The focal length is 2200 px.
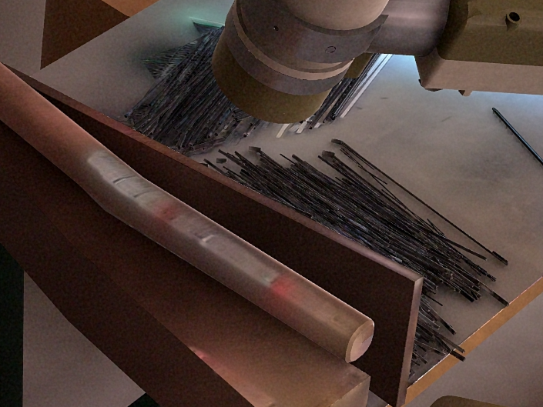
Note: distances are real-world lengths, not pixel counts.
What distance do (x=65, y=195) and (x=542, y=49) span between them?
660 mm

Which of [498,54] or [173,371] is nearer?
[498,54]

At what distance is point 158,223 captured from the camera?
166.9 centimetres

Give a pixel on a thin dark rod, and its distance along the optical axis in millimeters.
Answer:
(354, 231), 1818 millimeters

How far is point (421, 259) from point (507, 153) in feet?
0.601

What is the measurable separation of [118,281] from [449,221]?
1.104 feet

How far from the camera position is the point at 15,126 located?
1.757 meters

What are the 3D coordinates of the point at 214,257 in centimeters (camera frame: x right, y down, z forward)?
(-4.3, 4.0, 164.4)

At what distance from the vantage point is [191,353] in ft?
5.276

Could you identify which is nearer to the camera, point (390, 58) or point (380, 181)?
point (380, 181)

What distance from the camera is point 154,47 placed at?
2.023 m

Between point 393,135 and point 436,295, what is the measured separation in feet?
0.694

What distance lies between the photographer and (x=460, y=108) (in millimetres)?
1987

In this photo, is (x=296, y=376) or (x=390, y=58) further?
(x=390, y=58)

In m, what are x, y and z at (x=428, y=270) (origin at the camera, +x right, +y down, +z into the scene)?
(0.129, 0.055, 1.811)

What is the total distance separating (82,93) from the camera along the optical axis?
1.960 metres

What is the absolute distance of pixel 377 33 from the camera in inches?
44.09

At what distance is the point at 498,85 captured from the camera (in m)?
1.164
